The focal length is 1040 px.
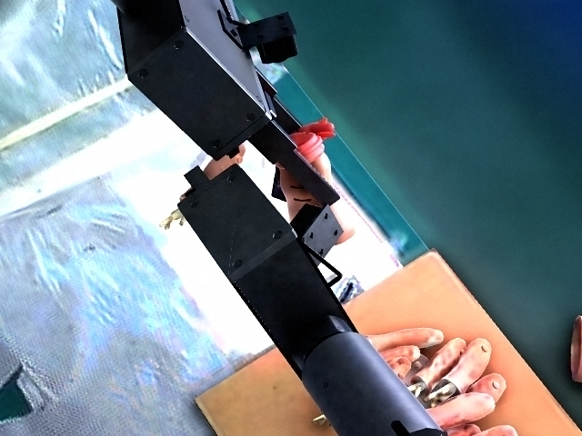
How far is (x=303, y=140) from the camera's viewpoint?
707 millimetres

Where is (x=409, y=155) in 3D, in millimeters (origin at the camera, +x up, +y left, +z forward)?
(56, -107, 936)

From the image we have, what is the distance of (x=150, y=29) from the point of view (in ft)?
1.90

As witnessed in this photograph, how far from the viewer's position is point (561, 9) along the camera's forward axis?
1.02m

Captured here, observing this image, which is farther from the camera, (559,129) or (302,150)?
(559,129)

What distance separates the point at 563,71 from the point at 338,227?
1.411 ft

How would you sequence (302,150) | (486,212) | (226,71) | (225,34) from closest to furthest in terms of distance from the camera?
(226,71) → (225,34) → (302,150) → (486,212)

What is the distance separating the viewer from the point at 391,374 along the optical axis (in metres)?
0.54

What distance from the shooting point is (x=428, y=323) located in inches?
32.99

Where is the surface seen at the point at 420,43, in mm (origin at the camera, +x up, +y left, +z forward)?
(168, -124, 996)

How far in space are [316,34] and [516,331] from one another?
0.34m

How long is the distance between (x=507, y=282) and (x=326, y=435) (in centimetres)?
21.1

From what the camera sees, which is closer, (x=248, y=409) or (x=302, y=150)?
(x=302, y=150)

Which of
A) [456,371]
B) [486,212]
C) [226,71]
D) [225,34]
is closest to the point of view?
[226,71]

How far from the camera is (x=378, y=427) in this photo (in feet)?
1.66

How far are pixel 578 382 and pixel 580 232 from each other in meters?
0.14

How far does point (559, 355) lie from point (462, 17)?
35.2cm

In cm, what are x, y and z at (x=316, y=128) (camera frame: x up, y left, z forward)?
(6.1, -1.8, 70.5)

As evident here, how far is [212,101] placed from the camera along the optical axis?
58.1 cm

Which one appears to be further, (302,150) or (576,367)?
(576,367)

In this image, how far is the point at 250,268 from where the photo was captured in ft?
1.76

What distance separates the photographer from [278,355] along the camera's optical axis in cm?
82.1

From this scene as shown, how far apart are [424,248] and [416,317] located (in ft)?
0.22
